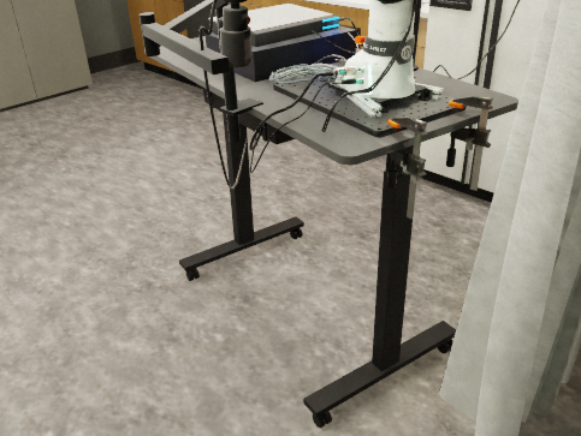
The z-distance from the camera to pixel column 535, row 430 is 175 cm.
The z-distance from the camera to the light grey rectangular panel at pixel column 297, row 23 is 174 cm.
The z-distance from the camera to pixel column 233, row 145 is 229 cm.
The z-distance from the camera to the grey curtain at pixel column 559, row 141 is 104 cm.
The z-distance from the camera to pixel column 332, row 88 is 152 cm.
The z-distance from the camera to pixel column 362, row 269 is 248 cm.
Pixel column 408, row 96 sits 144 cm from the camera.
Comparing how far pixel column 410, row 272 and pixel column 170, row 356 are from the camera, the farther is pixel column 410, row 272.
